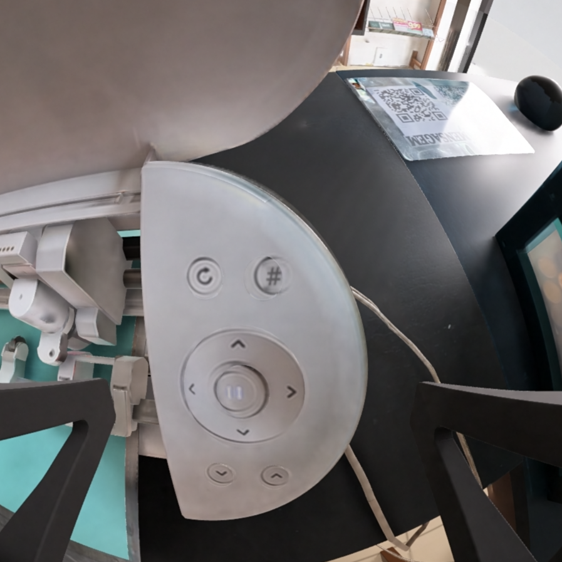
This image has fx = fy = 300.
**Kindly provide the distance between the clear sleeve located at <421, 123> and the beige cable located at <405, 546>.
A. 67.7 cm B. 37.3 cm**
B.

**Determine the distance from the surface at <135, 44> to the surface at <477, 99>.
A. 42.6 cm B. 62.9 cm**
A.

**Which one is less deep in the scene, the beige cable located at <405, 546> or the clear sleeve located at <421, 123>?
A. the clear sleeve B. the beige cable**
B.

